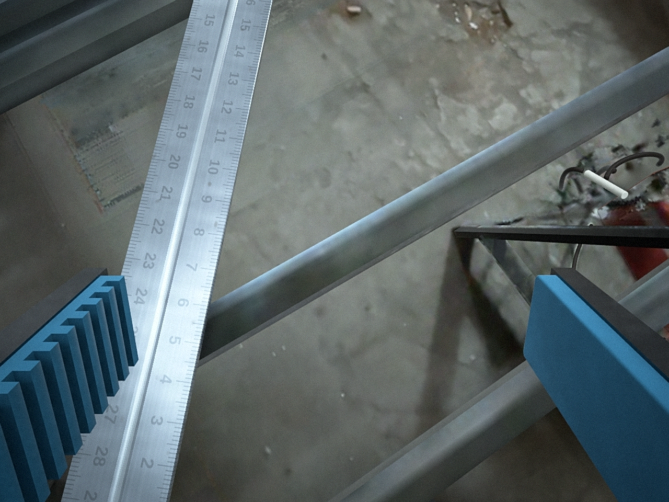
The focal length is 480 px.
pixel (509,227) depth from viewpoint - 35.0 in
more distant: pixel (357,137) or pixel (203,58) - pixel (357,137)
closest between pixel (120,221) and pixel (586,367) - pixel (586,367)
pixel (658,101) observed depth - 46.6 in
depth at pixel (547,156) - 6.0 in
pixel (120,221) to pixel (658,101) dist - 51.3 in
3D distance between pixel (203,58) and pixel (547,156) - 4.4 in
